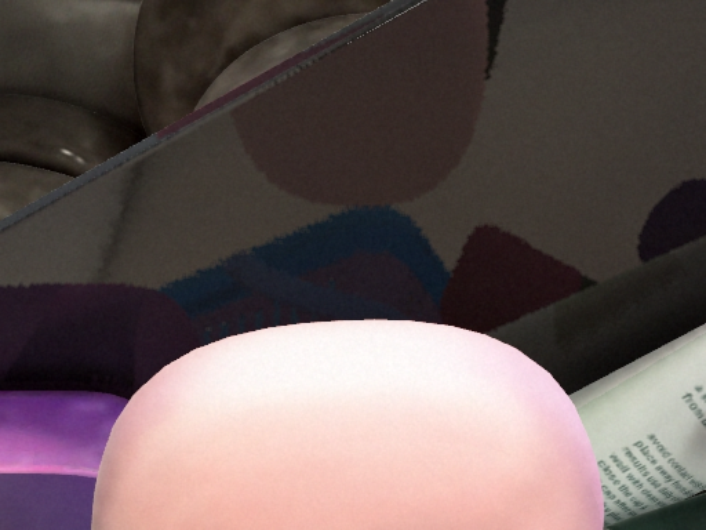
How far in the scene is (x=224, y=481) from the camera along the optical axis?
0.265ft

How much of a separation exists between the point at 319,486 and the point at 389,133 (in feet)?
0.24

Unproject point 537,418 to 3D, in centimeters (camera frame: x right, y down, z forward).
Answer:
(1.9, 1.6, 8.5)

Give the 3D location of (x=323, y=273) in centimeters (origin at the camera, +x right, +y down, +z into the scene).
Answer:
(-0.6, 0.2, 16.2)

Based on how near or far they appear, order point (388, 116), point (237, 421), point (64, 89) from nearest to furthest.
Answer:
point (237, 421)
point (388, 116)
point (64, 89)

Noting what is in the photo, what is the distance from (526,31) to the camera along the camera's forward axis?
0.410 ft

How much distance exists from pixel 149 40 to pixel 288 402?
1.099ft

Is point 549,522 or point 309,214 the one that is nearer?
point 549,522

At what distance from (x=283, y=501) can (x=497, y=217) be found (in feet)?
0.28

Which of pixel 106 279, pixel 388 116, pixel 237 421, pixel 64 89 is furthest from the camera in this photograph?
pixel 64 89

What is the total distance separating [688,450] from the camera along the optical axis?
167 mm

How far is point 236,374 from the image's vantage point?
0.273 ft

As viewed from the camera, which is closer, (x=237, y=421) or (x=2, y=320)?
(x=237, y=421)

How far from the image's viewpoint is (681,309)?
16.9 centimetres

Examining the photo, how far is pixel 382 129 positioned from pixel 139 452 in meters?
0.07

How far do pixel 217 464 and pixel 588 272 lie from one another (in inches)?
4.06

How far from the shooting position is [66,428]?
6.87 inches

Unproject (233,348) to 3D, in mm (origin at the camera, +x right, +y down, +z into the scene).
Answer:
(-13, 9, 86)

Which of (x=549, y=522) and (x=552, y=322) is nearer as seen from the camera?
(x=549, y=522)

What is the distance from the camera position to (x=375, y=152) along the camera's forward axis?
141mm

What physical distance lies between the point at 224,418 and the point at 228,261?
0.08 meters

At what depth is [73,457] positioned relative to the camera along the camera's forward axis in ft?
0.55

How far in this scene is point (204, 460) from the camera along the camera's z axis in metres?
0.08
